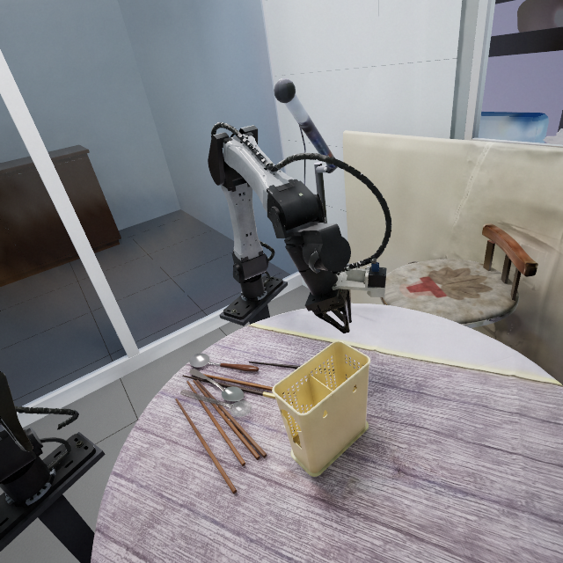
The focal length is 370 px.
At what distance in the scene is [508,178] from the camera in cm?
111.5

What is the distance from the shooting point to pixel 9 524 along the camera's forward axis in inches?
22.77

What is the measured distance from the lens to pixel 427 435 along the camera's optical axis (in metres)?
0.614

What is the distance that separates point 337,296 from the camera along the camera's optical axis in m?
0.640

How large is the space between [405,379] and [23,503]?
0.691m

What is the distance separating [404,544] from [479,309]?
2.411 feet

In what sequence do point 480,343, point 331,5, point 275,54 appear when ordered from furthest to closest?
point 275,54
point 331,5
point 480,343

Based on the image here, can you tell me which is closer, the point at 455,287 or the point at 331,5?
the point at 455,287

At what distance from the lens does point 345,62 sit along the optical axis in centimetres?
147.3

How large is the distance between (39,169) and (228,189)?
3.570 ft

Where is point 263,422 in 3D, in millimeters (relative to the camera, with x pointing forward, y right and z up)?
(688, -33, -262)

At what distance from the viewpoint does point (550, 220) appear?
1.067 metres

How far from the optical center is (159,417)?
2.404ft

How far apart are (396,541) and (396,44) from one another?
1.409 metres

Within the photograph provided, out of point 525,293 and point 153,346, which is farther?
point 153,346

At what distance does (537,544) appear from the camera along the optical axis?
0.469m

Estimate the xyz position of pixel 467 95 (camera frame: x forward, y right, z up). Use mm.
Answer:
(1153, 579, 579)
